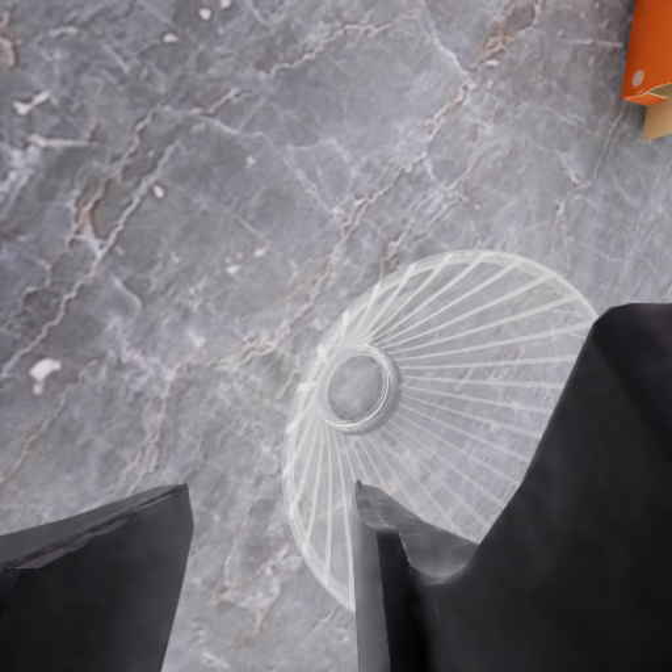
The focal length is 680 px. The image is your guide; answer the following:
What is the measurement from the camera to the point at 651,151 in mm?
275

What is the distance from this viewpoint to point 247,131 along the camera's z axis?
0.706 ft

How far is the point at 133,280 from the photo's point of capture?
0.21 metres

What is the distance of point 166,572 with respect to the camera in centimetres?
11.3

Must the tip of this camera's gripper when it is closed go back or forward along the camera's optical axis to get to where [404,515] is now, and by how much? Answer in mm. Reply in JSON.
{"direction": "back", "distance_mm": 30}

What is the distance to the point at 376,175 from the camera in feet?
0.77

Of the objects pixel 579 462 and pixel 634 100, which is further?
pixel 634 100

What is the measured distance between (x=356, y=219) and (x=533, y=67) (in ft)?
0.30

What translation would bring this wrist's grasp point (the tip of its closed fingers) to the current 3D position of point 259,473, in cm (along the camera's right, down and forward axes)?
(-1.3, 2.1, 10.6)

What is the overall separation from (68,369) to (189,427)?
42 millimetres

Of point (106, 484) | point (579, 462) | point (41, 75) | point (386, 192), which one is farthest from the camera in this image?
point (386, 192)

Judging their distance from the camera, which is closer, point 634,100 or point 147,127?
point 147,127

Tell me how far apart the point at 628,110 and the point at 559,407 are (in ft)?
0.93

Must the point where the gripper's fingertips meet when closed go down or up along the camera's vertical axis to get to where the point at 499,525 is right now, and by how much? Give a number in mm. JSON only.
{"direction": "up", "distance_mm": 17}

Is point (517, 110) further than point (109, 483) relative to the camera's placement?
Yes

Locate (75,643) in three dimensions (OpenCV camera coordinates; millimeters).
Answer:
(-29, 35, 76)

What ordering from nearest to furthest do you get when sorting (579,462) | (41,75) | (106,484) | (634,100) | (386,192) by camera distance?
(579,462), (41,75), (106,484), (386,192), (634,100)

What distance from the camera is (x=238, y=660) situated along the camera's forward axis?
0.24 metres

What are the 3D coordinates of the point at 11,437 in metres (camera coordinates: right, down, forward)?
(-0.097, 0.030, 0.202)

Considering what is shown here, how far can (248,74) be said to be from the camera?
21.3 cm

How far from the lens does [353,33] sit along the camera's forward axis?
22.4 centimetres

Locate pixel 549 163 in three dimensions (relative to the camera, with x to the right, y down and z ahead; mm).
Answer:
(81, -66, 258)

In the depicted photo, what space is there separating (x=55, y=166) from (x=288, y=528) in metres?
0.14

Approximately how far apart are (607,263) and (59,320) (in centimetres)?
20.6

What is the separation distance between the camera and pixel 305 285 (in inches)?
9.02

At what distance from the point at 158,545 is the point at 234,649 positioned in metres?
0.15

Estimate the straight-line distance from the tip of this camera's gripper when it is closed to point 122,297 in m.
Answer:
0.10
